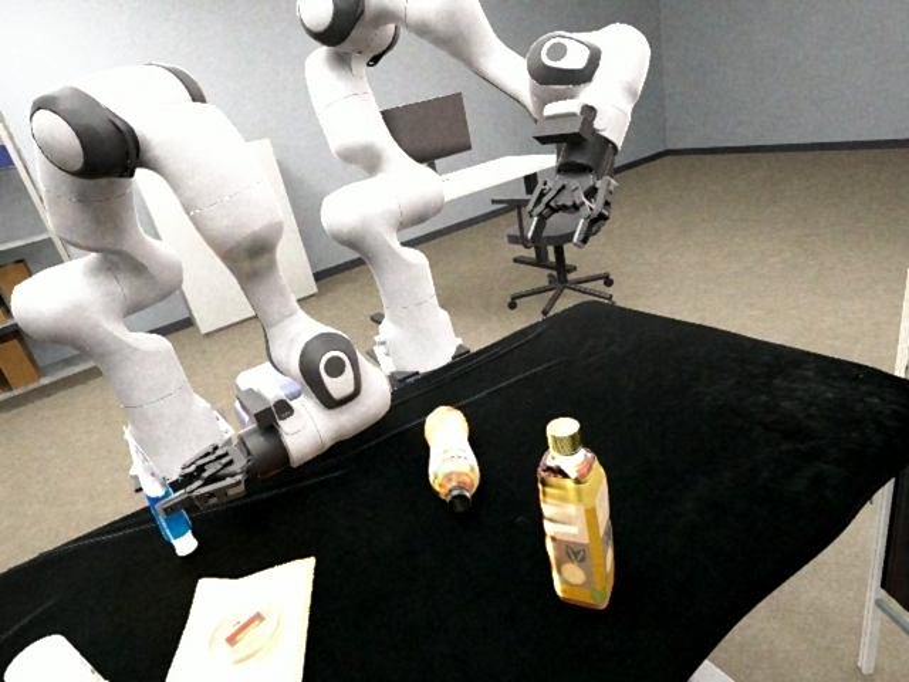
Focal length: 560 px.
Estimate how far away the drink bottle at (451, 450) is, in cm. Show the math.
Physical size: about 5.5 cm
Edges: (430, 454), (469, 448)
Apparent size = sqrt((469 - 430)^2 + (454 - 448)^2) = 39 px
Depth = focal length * physical size / apparent size = 560 * 5.5 / 39 = 79.0 cm
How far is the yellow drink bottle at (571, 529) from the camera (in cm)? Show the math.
Physical size: about 6.6 cm
Edges: (545, 532), (610, 525)
Apparent size = sqrt((610 - 545)^2 + (532 - 525)^2) = 65 px
Depth = focal length * physical size / apparent size = 560 * 6.6 / 65 = 56.9 cm
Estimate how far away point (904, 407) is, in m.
0.763
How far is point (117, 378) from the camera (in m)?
0.921
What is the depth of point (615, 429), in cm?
84.9
